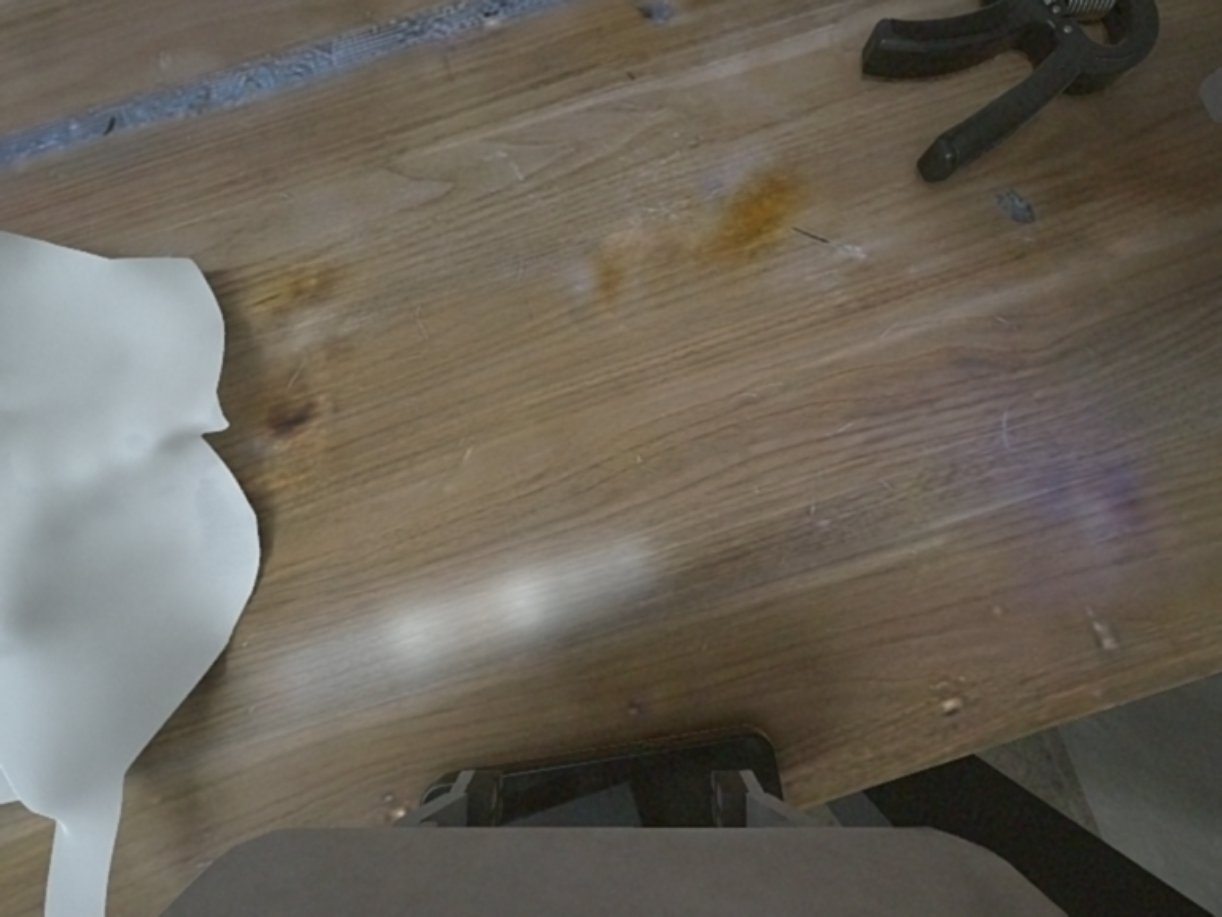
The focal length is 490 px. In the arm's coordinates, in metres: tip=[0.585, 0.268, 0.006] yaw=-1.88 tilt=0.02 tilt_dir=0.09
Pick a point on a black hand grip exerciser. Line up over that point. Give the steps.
Black hand grip exerciser: pixel (950, 45)
Going straight down, the gripper lands at: (608, 723)
Gap right in the image ≈ 0.180 m
Gap up in the image ≈ 0.345 m
Image right, in the arm's axes = (cos(yaw), sin(yaw)) = (cos(-1.88), sin(-1.88)) = (-0.304, -0.953)
Image up, in the arm's axes = (-sin(yaw), cos(yaw)) = (0.953, -0.304)
Move = gap right × image right + gap up × image up = 0.180 × (-0.304, -0.953) + 0.345 × (0.953, -0.304) = (0.274, -0.276) m
New position = tip + move = (0.585, 0.268) + (0.274, -0.276) = (0.859, -0.008) m
Length of the move = √(0.274² + (-0.276)²) = 0.389 m
Lined up before moving (within 0.02 m)? 0.389 ≥ 0.02, so no
